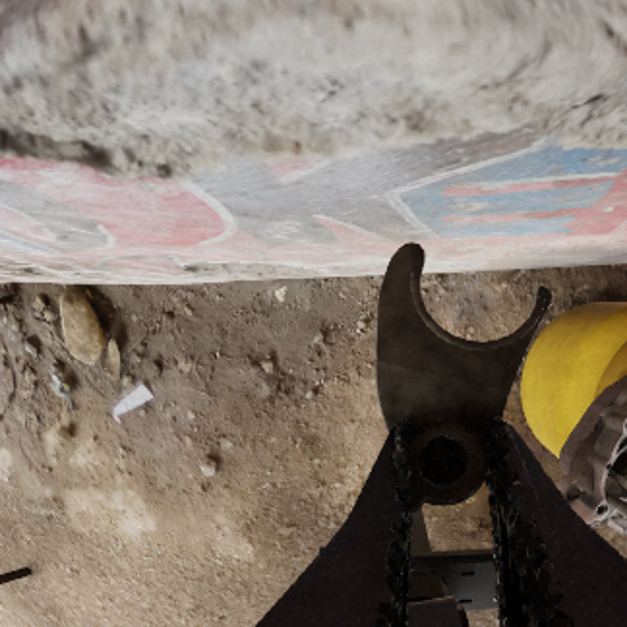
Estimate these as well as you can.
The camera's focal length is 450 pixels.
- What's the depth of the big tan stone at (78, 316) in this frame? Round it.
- 71 centimetres
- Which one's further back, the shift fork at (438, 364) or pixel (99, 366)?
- pixel (99, 366)
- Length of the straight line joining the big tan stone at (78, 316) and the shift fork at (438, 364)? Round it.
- 74 centimetres
